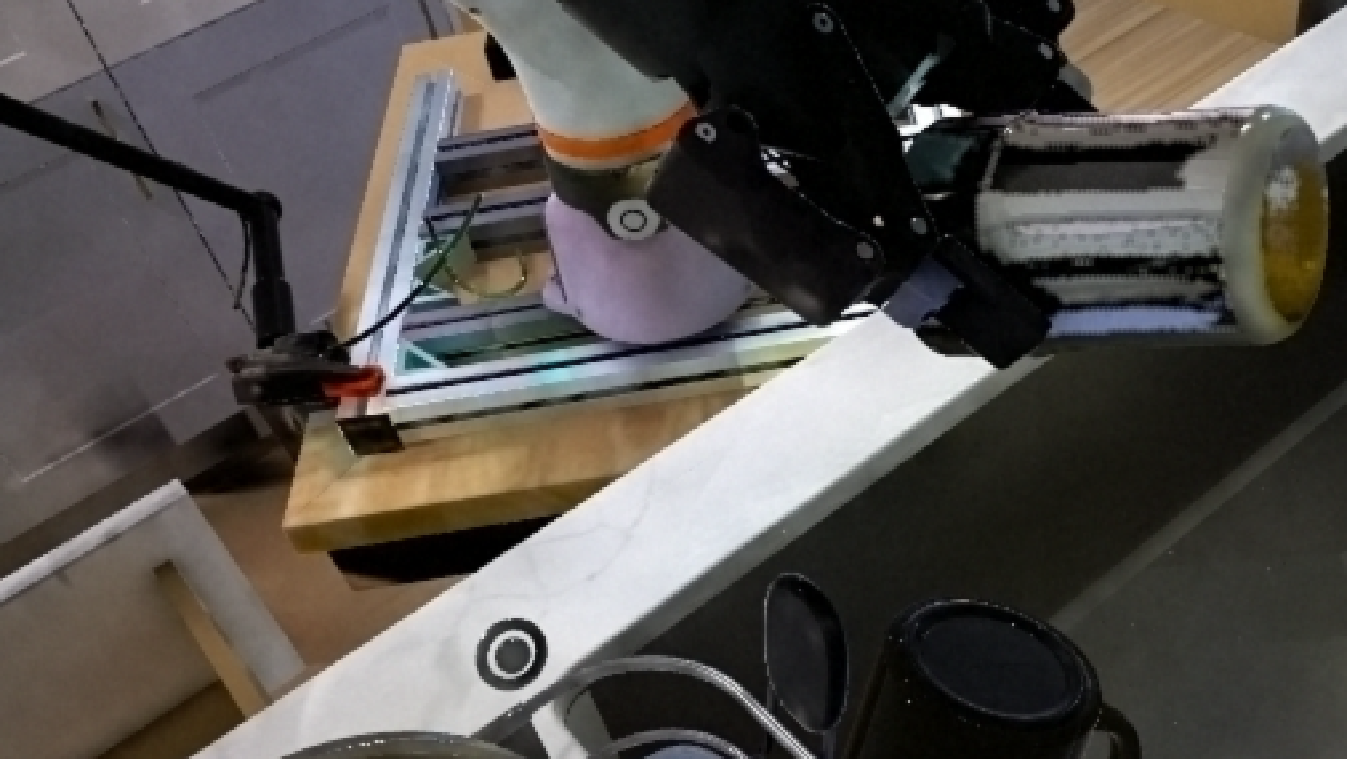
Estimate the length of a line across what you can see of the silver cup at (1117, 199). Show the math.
True span ≈ 6.0 cm
Opposite edges: (1113, 112), (1125, 348)
Apparent span = √((1125 − 1113)² + (348 − 112)²) = 236 px
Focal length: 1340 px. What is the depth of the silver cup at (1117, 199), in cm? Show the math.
Depth = focal length × true span ÷ apparent span = 1340 × 6.0 ÷ 236 = 34.1 cm
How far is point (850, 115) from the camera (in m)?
0.33
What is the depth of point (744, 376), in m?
0.98
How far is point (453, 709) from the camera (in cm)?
58.5
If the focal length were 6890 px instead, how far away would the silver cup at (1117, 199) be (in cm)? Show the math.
Depth = focal length × true span ÷ apparent span = 6890 × 6.0 ÷ 236 = 175.2 cm
